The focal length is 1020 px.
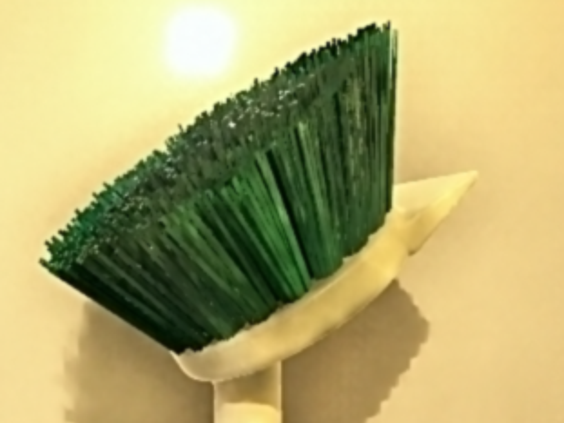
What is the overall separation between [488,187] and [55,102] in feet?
0.271

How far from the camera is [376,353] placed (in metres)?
0.185

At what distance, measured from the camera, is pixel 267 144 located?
135 mm

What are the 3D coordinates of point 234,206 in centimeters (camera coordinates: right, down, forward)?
(-0.6, -0.1, 12.4)

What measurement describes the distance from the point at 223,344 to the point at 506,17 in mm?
100

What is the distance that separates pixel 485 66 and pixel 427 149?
0.020m

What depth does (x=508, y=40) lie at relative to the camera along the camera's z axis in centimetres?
20.2

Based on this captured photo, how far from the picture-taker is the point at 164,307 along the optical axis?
13.5 centimetres

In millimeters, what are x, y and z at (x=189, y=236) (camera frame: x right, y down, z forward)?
(-11, 3, 123)

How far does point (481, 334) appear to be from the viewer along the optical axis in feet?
0.616

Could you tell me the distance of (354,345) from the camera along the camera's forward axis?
18.5cm

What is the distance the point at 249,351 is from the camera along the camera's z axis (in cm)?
13.7

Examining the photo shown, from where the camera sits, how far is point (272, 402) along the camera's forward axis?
146 millimetres

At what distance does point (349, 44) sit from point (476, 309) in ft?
0.196

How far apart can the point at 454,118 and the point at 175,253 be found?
8.5cm

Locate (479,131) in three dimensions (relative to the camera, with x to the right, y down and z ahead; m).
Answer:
(0.037, -0.015, 0.197)

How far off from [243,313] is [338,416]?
5.4 cm

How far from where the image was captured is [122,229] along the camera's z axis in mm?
133
